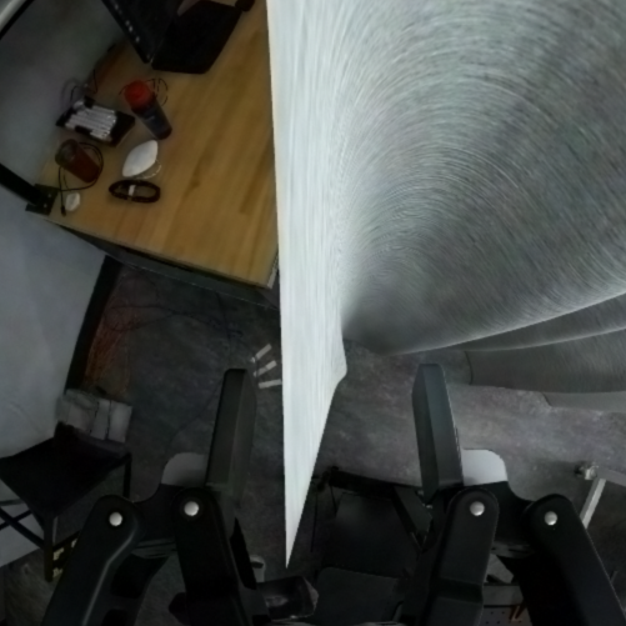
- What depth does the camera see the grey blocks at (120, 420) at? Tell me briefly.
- Close to 166.4 centimetres.
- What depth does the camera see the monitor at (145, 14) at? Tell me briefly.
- Close to 81.5 centimetres.
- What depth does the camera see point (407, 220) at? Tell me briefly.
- Close to 31.1 centimetres.
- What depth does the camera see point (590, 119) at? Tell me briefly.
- Close to 11.5 centimetres.
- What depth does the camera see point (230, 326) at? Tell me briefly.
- Close to 170.8 centimetres.
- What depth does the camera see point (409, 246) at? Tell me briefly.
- Close to 37.7 centimetres.
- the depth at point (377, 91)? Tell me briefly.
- It's about 12.2 centimetres away.
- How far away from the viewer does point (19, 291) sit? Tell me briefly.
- Depth: 116.9 centimetres.
